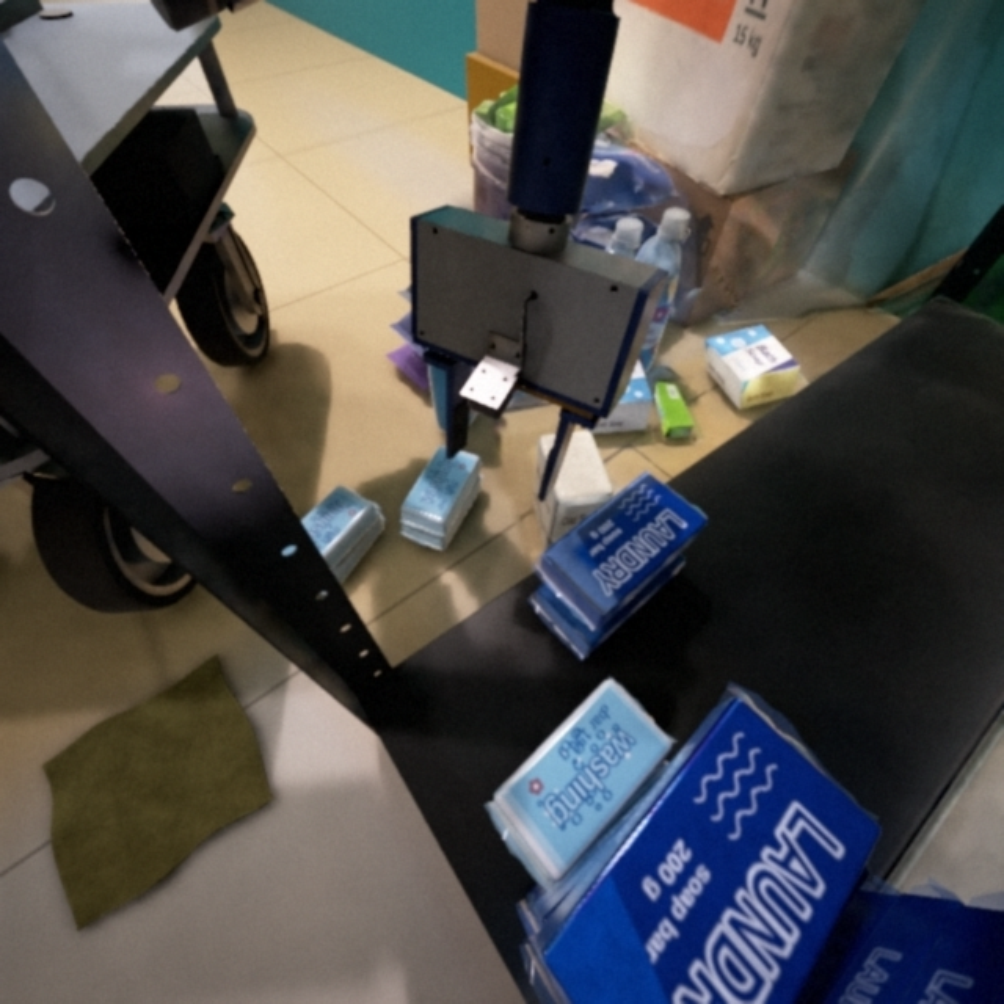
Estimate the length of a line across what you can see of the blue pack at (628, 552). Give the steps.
Actual span ≈ 6.4 cm
Edges: (591, 513), (652, 578)
Apparent span = √((652 − 591)² + (578 − 513)²) = 89 px
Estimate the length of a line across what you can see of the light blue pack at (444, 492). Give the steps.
Actual span ≈ 5.5 cm
Edges: (418, 478), (464, 503)
Apparent span = √((464 − 418)² + (503 − 478)²) = 52 px
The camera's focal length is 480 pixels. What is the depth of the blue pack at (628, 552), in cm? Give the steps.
Depth = focal length × actual span ÷ apparent span = 480 × 6.4 ÷ 89 = 34.5 cm
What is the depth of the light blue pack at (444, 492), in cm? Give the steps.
Depth = focal length × actual span ÷ apparent span = 480 × 5.5 ÷ 52 = 50.8 cm
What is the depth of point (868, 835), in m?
0.173
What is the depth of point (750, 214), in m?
0.648
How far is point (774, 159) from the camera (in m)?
0.607
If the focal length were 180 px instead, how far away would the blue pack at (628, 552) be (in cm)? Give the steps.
Depth = focal length × actual span ÷ apparent span = 180 × 6.4 ÷ 89 = 12.9 cm
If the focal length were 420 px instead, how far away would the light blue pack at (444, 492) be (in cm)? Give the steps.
Depth = focal length × actual span ÷ apparent span = 420 × 5.5 ÷ 52 = 44.4 cm
